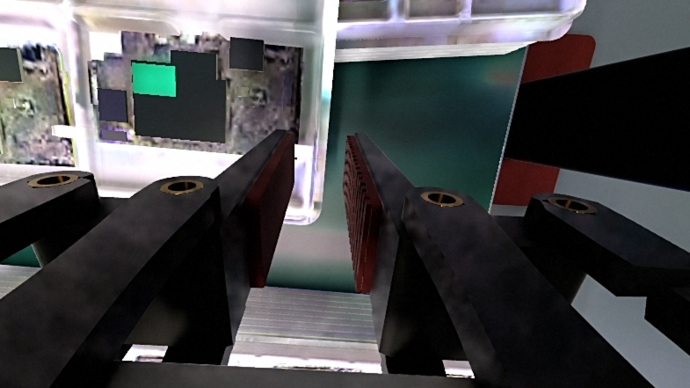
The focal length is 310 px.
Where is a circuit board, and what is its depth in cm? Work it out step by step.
Position in the image: (215, 92)
Edge pixels: (88, 81), (301, 100)
Span in pixels = √((301 - 88)² + (100 - 81)²) = 214 px
Actual span ≈ 9.6 cm
Distance from the camera = focal length × actual span / span in pixels = 310 × 9.6 / 214 = 13.9 cm
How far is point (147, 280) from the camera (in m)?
0.029
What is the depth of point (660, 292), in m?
0.029
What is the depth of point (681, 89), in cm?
34.6
